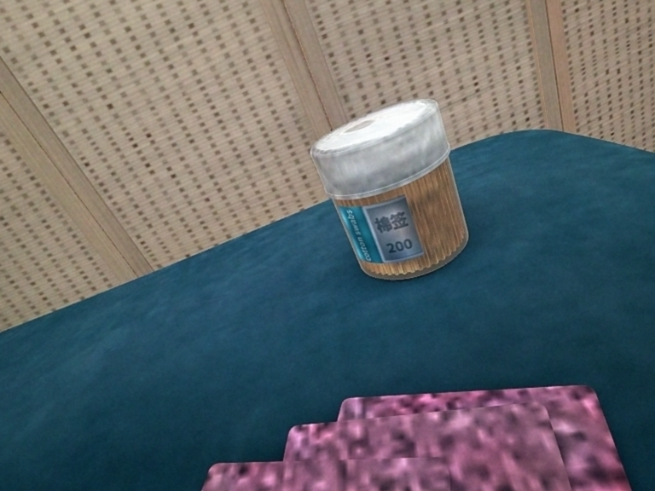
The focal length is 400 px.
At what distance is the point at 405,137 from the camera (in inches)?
7.35

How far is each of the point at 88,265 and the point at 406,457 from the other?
0.886 meters

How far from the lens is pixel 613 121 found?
948 mm

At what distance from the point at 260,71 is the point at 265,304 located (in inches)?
23.04

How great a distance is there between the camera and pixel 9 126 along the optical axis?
70.7cm

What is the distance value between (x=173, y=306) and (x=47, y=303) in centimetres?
72.6

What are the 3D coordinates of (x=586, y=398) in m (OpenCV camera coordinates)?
(0.080, 0.047, 0.124)

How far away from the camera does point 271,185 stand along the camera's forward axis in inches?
31.86

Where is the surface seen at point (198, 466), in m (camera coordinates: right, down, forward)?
(-0.054, 0.092, 0.166)

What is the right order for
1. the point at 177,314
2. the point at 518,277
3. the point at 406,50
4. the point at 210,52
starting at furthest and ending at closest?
the point at 406,50, the point at 210,52, the point at 177,314, the point at 518,277

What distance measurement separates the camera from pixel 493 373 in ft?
0.494

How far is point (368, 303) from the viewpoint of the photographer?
22.0 cm

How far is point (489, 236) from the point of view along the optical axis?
0.757ft

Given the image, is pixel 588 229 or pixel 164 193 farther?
pixel 164 193

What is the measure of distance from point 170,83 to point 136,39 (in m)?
0.082

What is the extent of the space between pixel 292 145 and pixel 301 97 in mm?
91

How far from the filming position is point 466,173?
32.0cm

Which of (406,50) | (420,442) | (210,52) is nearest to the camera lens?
(420,442)

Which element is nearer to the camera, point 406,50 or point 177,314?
point 177,314

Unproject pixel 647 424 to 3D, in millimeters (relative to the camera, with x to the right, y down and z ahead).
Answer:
(93, 52, 116)

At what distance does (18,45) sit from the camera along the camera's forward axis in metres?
0.667

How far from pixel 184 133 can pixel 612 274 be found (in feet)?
2.408

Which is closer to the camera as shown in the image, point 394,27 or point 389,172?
point 389,172
